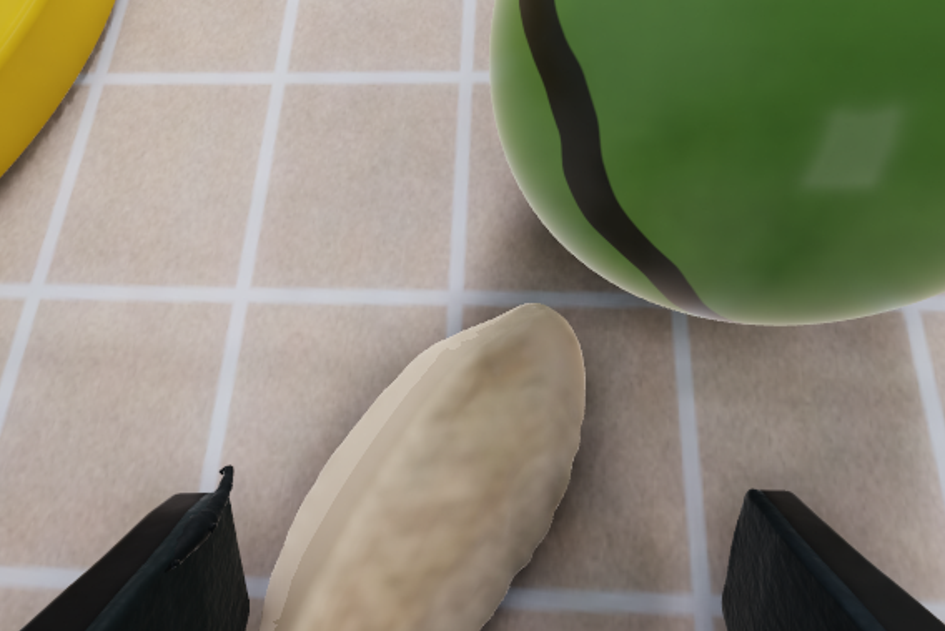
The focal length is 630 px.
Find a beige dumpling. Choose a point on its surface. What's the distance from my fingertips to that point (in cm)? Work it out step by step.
Where the fingertips would meet: at (481, 543), depth ≈ 8.0 cm
Beige dumpling: at (496, 485), depth ≈ 8.6 cm
Forward = object depth - fingertip depth = 8.6 - 8.0 = 0.6 cm
Right of the fingertips ≈ 0.2 cm
Down from the fingertips ≈ -0.5 cm
Straight-line distance = √(forward² + right² + down²) = √(0.6² + 0.2² + (-0.5)²) = 0.8 cm
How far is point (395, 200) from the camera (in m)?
0.120
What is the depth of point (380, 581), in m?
0.076
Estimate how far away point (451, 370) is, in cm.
8.1
